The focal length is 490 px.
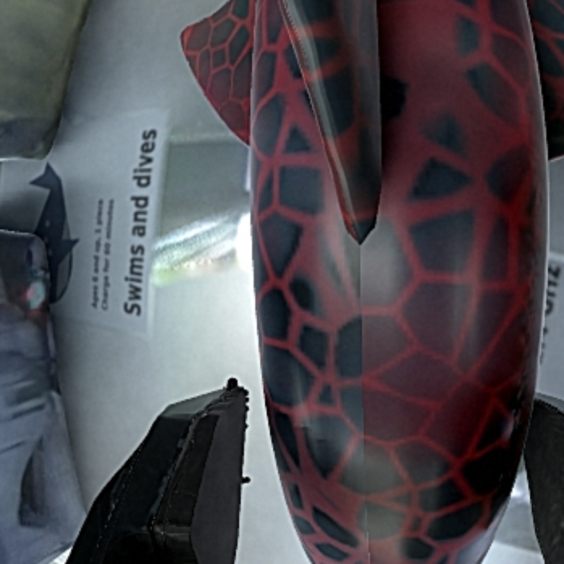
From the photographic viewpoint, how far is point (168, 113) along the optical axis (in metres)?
0.208

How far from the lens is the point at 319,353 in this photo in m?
0.071

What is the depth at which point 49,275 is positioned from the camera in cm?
25.0

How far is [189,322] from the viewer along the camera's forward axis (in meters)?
0.208

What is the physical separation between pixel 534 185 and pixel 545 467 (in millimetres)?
51

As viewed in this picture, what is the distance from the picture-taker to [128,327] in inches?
8.85

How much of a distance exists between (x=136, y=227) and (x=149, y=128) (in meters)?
0.046

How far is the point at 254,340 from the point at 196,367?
33mm

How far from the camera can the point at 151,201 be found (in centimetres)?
21.5

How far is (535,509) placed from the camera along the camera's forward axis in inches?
3.07

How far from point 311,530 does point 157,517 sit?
0.129 feet

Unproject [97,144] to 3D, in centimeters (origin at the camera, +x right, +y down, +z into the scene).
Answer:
(-9.1, -7.2, 23.0)

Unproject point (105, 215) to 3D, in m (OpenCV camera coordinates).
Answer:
(-0.085, -0.035, 0.228)

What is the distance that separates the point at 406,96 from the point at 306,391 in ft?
0.149

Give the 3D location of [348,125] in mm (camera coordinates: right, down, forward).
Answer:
(7, -18, 55)

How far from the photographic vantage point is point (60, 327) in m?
0.250

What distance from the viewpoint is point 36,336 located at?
0.243 m

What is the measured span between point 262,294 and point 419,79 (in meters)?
0.040
